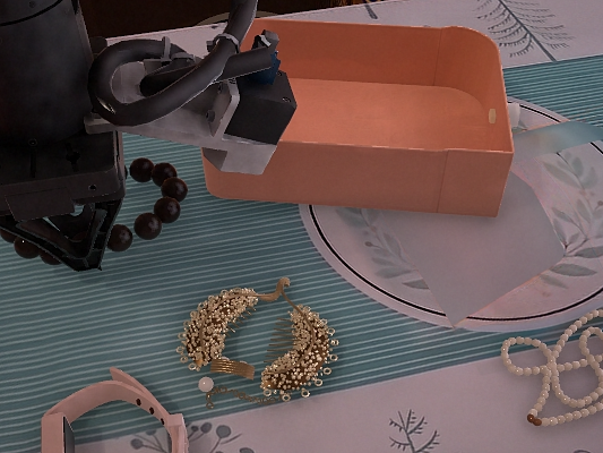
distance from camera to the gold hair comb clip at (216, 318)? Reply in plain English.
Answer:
Approximately 14.4in.
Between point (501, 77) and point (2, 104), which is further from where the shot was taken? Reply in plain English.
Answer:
The more distant is point (501, 77).
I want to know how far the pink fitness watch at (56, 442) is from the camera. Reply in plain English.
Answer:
12.1in or so.
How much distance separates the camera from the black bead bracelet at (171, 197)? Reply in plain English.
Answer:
15.7in.
